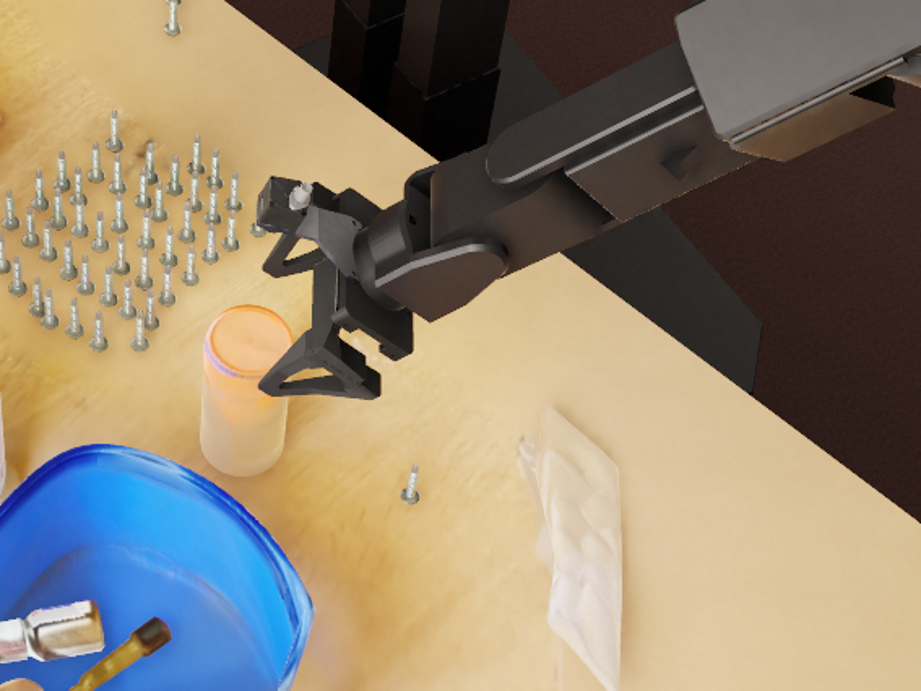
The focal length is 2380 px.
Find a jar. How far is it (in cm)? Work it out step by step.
Position in the image: (236, 434)
Opposite edges: (201, 419), (285, 427)
Size in the image = √((285 − 201)² + (427 − 419)²) = 84 px
Actual size ≈ 5.8 cm
Depth = focal length × actual size / size in the image = 2380 × 5.8 / 84 = 164.3 cm
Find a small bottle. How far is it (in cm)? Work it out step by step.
Position in the image: (75, 626)
Opposite edges: (26, 638), (102, 624)
Size in the image = √((102 − 26)² + (638 − 624)²) = 77 px
Actual size ≈ 4.9 cm
Depth = focal length × actual size / size in the image = 2380 × 4.9 / 77 = 151.5 cm
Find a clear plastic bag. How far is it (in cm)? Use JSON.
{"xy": [596, 592], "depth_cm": 158.4}
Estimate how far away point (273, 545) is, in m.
1.508
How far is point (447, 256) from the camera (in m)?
1.458
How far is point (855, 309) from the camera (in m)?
2.740
